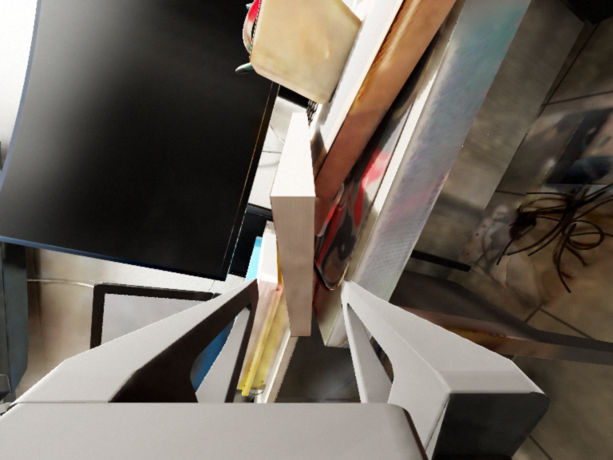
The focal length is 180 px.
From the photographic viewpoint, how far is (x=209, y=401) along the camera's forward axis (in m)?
0.071

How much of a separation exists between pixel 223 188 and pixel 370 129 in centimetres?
30.6

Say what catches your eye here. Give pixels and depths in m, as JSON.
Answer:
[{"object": "beige pen holder", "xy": [299, 52], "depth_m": 0.200}, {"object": "blue book", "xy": [251, 272], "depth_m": 0.294}]

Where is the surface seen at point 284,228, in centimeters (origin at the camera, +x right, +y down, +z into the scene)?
(-1.2, -0.1, 10.0)

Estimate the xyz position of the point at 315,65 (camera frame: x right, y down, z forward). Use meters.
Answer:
(0.010, -0.186, 0.207)

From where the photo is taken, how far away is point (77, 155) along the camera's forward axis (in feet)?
1.019

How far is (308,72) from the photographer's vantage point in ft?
0.687

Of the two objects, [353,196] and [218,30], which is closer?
[353,196]

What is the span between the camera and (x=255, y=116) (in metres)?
0.364

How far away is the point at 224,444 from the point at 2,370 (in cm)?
103.6

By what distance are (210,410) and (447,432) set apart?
0.046 metres

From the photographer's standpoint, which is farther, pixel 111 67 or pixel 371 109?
pixel 111 67

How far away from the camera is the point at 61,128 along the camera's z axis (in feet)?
0.994

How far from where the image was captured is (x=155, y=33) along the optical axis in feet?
1.021

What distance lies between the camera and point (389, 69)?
0.427 ft

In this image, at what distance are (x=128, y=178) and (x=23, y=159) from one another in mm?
141

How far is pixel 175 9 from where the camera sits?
0.310 metres

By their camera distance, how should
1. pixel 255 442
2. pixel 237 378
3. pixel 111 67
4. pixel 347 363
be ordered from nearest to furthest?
pixel 255 442, pixel 237 378, pixel 111 67, pixel 347 363
